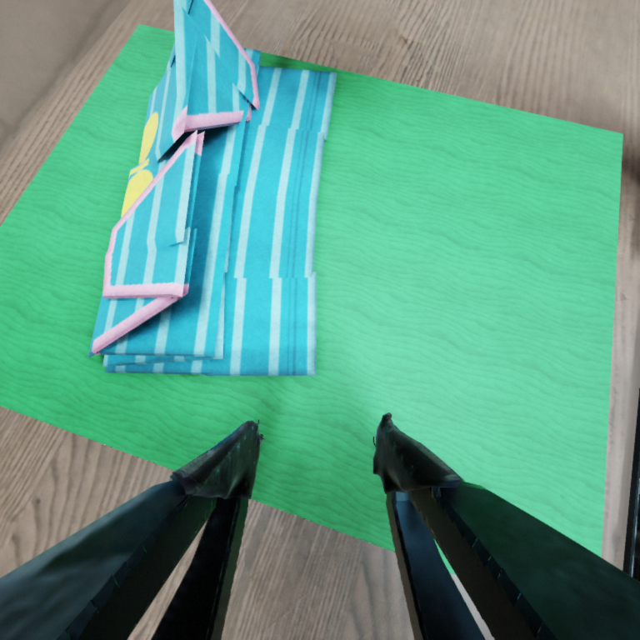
Tell me the sideways distance I'd have to cover to line up with point [4, 498]. (Unit: cm) Just the number. Count right as positive.
-27.4
Is the striped garment at [232, 169] leftward or rightward of the gripper?
left
The striped garment at [232, 169] — how far ahead of the fingertips along the approach axis, in cm? Just the number.
15.9
how far left or right do the fingers have to go to be in line with point [617, 530]
(Unit: cm) Just the number. Positive means right.
+25.2
How far away from the fingertips is point [403, 422], in cm? Just the number.
10.1
Which direction, up or down in its own view, must the hand go to point right at the striped garment at [232, 169]?
up
need the TCP aimed at point [617, 530], camera frame up or down?
down
Robot, how far forward along the approach axis is point [617, 530] from your fingertips, in cm? Just the number.
7.3
